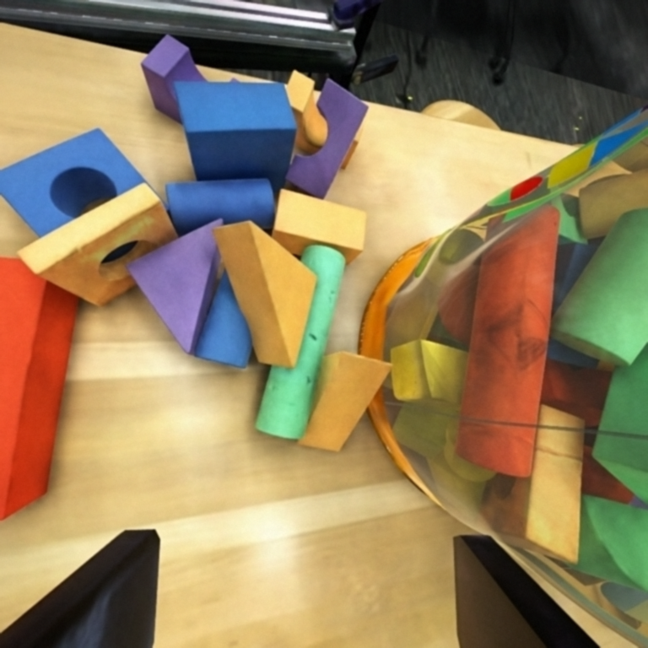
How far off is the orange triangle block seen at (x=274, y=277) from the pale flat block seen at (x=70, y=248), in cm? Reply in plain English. I'd say 11.0 cm.
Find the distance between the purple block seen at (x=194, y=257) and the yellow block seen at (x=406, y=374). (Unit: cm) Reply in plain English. That's roughly 17.2 cm.
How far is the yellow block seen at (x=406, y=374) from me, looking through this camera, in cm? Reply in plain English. It's about 20.6 cm away.
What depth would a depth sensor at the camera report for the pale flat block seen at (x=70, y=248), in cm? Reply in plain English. Looks like 15.7 cm.
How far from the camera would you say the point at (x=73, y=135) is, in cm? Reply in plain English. Close to 23.7 cm.
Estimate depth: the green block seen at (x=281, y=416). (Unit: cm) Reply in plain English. Roughly 20.9 cm.
